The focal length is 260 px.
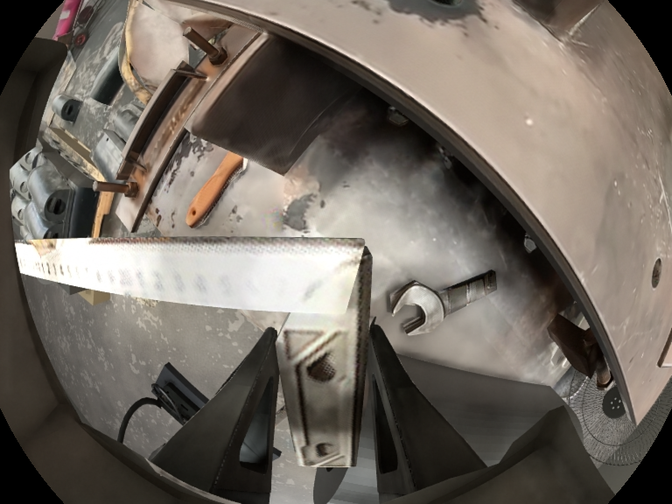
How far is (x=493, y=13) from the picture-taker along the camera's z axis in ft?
0.208

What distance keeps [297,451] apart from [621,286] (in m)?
0.202

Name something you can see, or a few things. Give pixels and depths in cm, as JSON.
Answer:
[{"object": "clamp bar", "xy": [128, 211], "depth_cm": 26.9}, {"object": "open-end wrench", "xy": [441, 308], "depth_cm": 24.8}, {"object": "try square", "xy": [332, 307], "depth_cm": 8.2}]

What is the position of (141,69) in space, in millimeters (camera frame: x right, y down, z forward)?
(-249, -234, 198)

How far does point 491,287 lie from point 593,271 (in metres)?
0.173

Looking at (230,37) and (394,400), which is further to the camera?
(230,37)

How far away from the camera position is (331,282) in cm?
8.0

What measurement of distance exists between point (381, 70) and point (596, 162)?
107 mm

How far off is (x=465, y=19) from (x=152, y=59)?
367 mm

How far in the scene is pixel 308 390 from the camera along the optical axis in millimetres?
100

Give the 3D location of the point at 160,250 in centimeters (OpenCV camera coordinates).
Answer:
(-6.4, 0.0, 7.8)

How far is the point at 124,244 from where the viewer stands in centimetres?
7.8

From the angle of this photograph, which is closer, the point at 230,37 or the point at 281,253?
the point at 281,253

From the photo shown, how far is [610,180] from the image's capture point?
0.068 m

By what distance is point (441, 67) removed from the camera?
7.3 cm

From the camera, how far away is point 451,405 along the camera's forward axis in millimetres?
189

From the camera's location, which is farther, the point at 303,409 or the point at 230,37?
the point at 230,37

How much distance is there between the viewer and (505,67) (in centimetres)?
6.9
